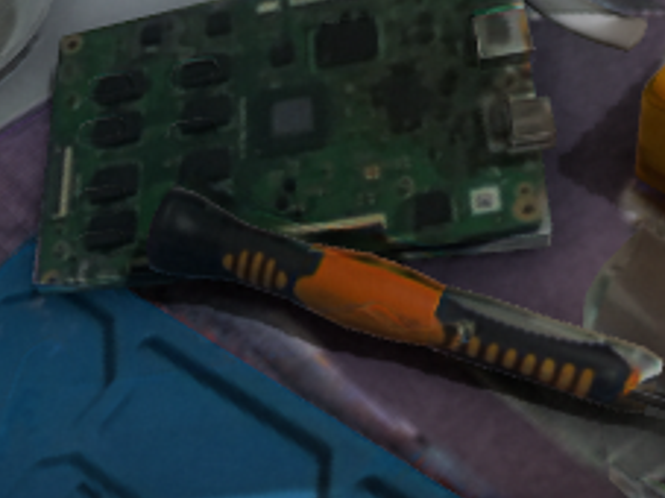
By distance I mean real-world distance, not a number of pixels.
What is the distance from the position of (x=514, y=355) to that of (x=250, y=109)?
9.0cm

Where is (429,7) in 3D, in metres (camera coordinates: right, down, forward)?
(0.021, -0.056, 0.268)

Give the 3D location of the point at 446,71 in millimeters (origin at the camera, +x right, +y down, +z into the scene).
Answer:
(25, -39, 256)

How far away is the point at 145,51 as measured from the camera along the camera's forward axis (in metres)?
0.272

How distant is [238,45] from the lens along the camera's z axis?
10.58 inches

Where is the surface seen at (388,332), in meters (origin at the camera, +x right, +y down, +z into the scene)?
(0.010, 0.016, 0.212)

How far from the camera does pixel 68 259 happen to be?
0.238 metres

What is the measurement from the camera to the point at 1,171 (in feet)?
0.867

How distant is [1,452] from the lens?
0.716 feet

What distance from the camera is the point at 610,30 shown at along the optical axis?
0.261 m

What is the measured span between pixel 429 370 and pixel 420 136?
55mm

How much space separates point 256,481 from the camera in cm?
20.8

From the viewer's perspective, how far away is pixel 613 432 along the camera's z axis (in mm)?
208

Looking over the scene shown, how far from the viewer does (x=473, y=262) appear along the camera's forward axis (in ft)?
0.765
